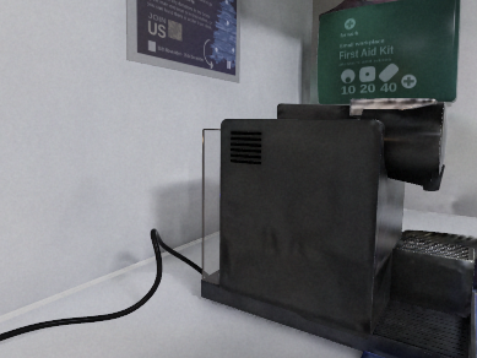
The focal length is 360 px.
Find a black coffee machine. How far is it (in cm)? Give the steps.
Position in the image: (337, 245)
Opposite edges: (339, 104), (339, 342)
Span in pixels = 342 − 104 = 238 px
True span ≈ 25.8 cm
Distance from the camera = focal length × true span / span in pixels = 360 × 25.8 / 238 = 39.0 cm
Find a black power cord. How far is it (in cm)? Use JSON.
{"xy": [155, 244], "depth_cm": 43.5}
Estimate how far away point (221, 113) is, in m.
0.77
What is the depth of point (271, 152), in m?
0.41
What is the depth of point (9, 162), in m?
0.42
